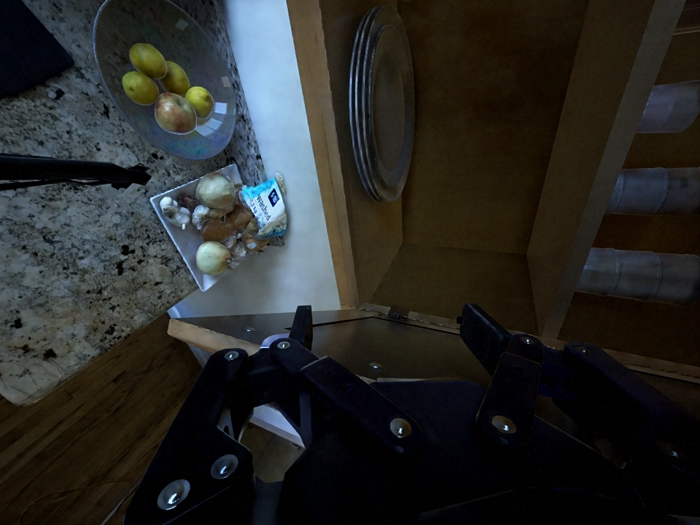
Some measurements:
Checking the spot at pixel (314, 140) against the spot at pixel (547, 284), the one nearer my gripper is the spot at pixel (314, 140).
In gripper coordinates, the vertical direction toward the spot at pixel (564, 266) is down.
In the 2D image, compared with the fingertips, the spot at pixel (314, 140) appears higher.
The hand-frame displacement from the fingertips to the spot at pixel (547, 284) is 29.7 cm right, 7.6 cm down and 23.2 cm forward.
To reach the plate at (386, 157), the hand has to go right.
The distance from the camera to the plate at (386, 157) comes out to 44.3 cm.
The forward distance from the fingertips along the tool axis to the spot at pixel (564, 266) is 17.8 cm.
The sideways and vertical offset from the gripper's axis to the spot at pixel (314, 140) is 5.8 cm left and 13.0 cm up.
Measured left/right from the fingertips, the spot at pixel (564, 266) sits 26.8 cm right.
